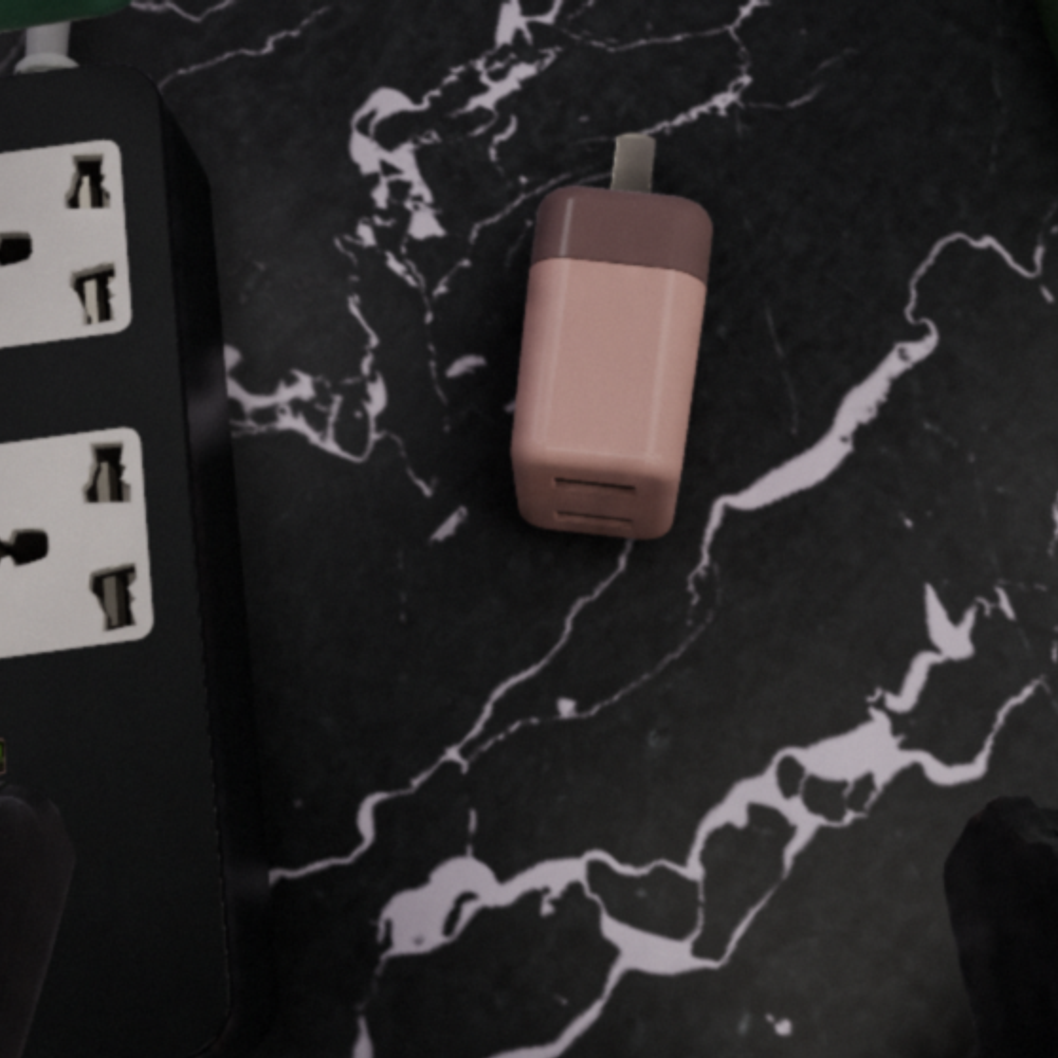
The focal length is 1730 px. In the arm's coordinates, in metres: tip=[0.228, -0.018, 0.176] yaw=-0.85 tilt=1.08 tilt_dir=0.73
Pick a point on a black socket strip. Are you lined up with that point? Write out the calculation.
Black socket strip: pixel (14, 520)
Spot straight below the gripper: (562, 897)
Gap right in the picture ≈ -0.083 m
Gap up in the picture ≈ 0.053 m
Picture right, in the arm's axes = (cos(yaw), sin(yaw)) = (cos(-0.85), sin(-0.85)) = (0.660, -0.751)
Picture up, in the arm's axes = (-sin(yaw), cos(yaw)) = (0.751, 0.660)
Move = gap right × picture right + gap up × picture up = -0.083 × (0.660, -0.751) + 0.053 × (0.751, 0.660) = (-0.015, 0.097) m
Target = tip + move = (0.228, -0.018) + (-0.015, 0.097) = (0.213, 0.079) m
Length of the move = √((-0.015)² + 0.097²) = 0.098 m
Lined up (within 0.02 m)? 0.098 ≥ 0.02, so no
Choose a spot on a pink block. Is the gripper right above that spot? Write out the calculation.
Pink block: pixel (586, 279)
Spot straight below the gripper: (562, 897)
Gap right in the picture ≈ 0.002 m
Gap up in the picture ≈ 0.089 m
Picture right, in the arm's axes = (cos(yaw), sin(yaw)) = (cos(-0.85), sin(-0.85)) = (0.660, -0.751)
Picture up, in the arm's axes = (-sin(yaw), cos(yaw)) = (0.751, 0.660)
Move = gap right × picture right + gap up × picture up = 0.002 × (0.660, -0.751) + 0.089 × (0.751, 0.660) = (0.068, 0.057) m
Target = tip + move = (0.228, -0.018) + (0.068, 0.057) = (0.296, 0.039) m
Length of the move = √(0.068² + 0.057²) = 0.089 m
Lined up (within 0.02 m)? 0.089 ≥ 0.02, so no
